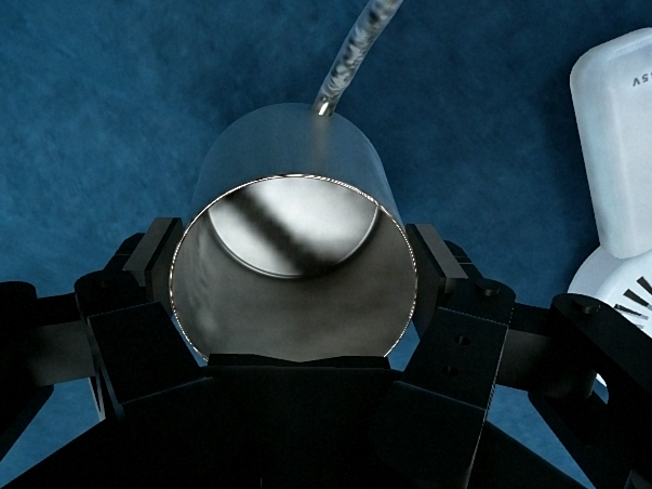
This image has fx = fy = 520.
<question>What is the range offset of the silver metal pitcher seen at column 334, row 281 behind the surface at column 451, row 479? Use cm.</question>
<answer>~14.6 centimeters</answer>
<question>What is the range offset of the surface at column 320, row 222 behind the surface at column 409, row 275? Use cm.</question>
<answer>~6.2 centimeters</answer>
<question>What is the range offset of the surface at column 244, row 250 behind the surface at column 389, row 400? Use cm.</question>
<answer>~13.9 centimeters</answer>
<question>What is the range offset of the surface at column 234, row 130 behind the surface at column 587, row 381? Use cm.</question>
<answer>~6.3 centimeters</answer>
